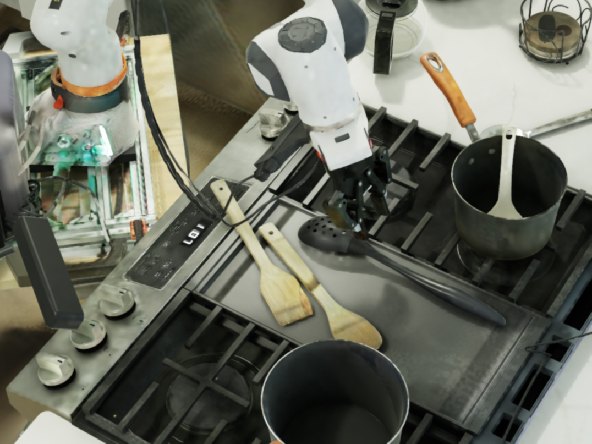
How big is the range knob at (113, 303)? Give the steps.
Physical size ≈ 4.4 cm
Endpoints: (111, 316), (117, 287)
Size in pixels = √((117 − 111)² + (316 − 287)²) = 30 px
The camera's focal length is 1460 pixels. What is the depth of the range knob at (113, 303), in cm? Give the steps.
Distance from the camera = focal length × physical size ÷ size in pixels = 1460 × 4.4 ÷ 30 = 214.1 cm
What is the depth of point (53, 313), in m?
1.814
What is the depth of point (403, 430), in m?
2.084
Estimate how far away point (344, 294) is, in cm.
219.7
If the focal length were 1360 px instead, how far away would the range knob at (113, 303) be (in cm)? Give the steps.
Distance from the camera = focal length × physical size ÷ size in pixels = 1360 × 4.4 ÷ 30 = 199.5 cm
